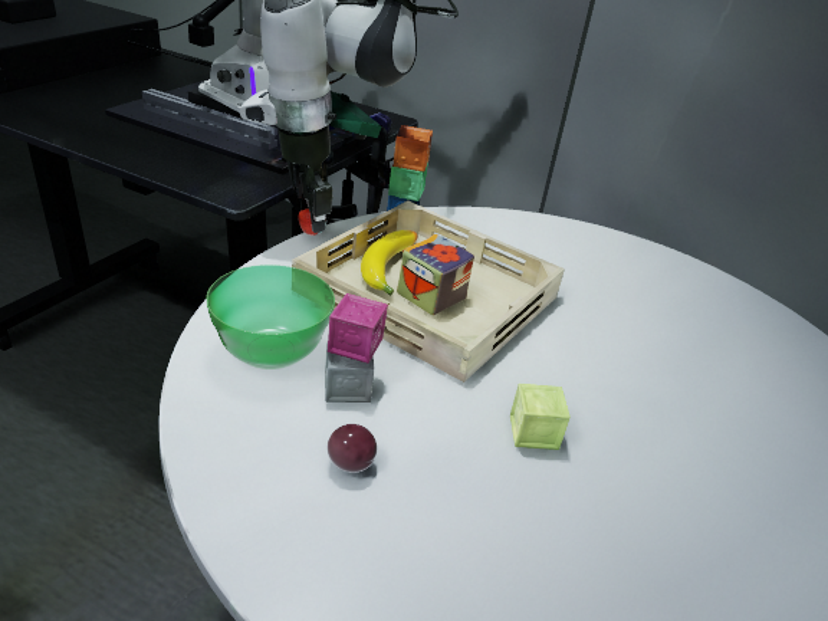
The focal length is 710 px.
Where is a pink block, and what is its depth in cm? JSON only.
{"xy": [352, 329], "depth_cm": 81.3}
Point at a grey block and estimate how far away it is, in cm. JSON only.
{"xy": [342, 373], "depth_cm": 82.6}
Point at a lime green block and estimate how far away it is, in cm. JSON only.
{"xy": [535, 413], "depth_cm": 80.0}
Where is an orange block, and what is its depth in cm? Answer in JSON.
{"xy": [413, 138], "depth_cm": 114.8}
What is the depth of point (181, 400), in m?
0.81
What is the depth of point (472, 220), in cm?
129.0
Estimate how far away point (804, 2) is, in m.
1.73
